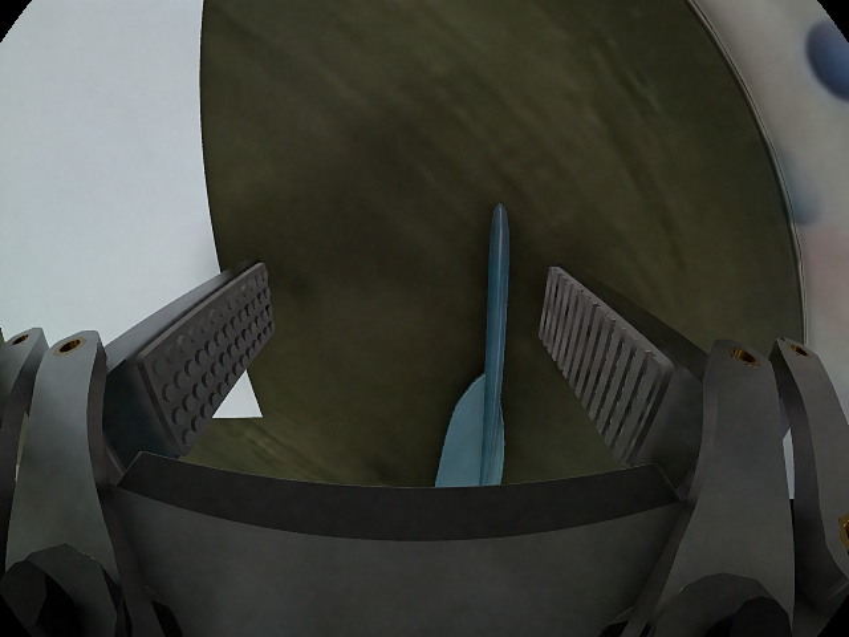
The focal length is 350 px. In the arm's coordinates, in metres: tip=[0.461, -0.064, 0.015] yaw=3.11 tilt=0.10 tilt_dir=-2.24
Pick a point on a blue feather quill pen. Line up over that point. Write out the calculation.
Blue feather quill pen: pixel (468, 438)
Spot straight below the gripper: (405, 273)
Offset right in the picture ≈ 0.028 m
Offset up in the picture ≈ -0.072 m
Picture right, in the arm's axes = (cos(yaw), sin(yaw)) = (cos(3.11), sin(3.11)) = (-1.000, 0.032)
Picture up, in the arm's axes = (-sin(yaw), cos(yaw)) = (-0.032, -1.000)
Move = offset right × picture right + offset up × picture up = 0.028 × (-1.000, 0.032) + (-0.072) × (-0.032, -1.000) = (-0.026, 0.073) m
Goal = tip + move = (0.461, -0.064) + (-0.026, 0.073) = (0.435, 0.009) m
Distance to move = √((-0.026)² + 0.073²) = 0.077 m
Already lined up (within 0.02 m)? 0.077 ≥ 0.02, so no
